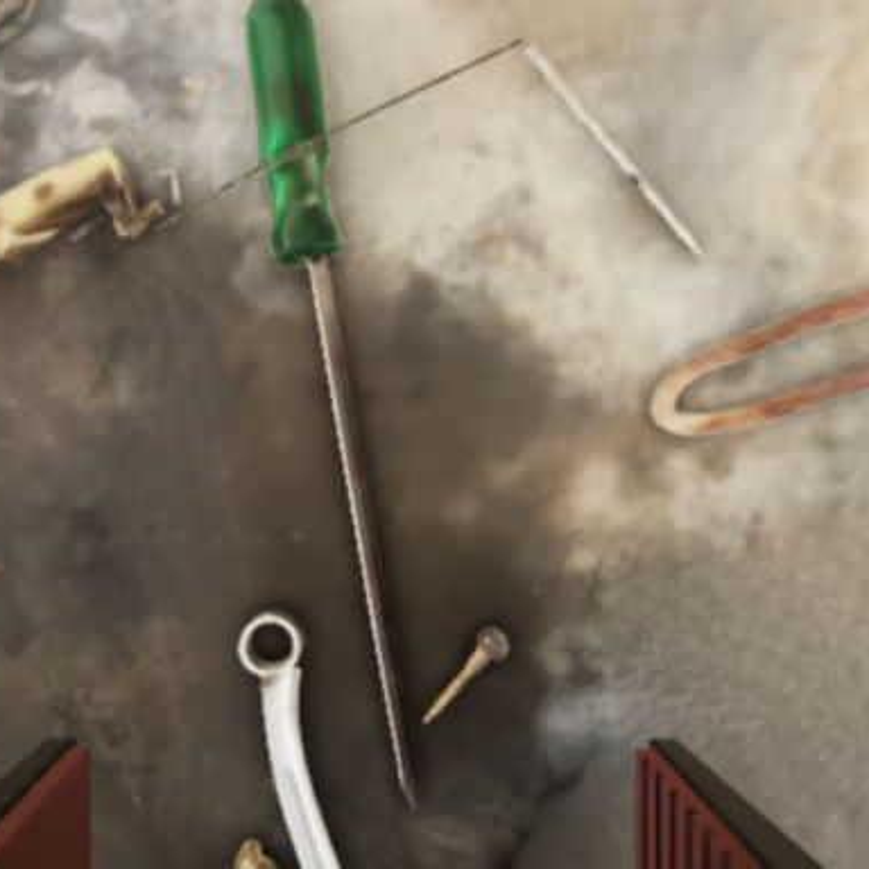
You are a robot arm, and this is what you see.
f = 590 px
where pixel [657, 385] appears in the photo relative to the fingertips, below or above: above
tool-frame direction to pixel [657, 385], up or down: up
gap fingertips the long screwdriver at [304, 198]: 19.8 centimeters
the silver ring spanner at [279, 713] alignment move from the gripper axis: 3.4 centimeters to the left, 5.1 centimeters down
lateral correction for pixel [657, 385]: 12.4 centimeters to the right
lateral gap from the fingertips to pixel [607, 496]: 10.3 centimeters to the right
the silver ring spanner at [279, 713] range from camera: 23.5 centimeters
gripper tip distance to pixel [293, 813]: 15.2 centimeters
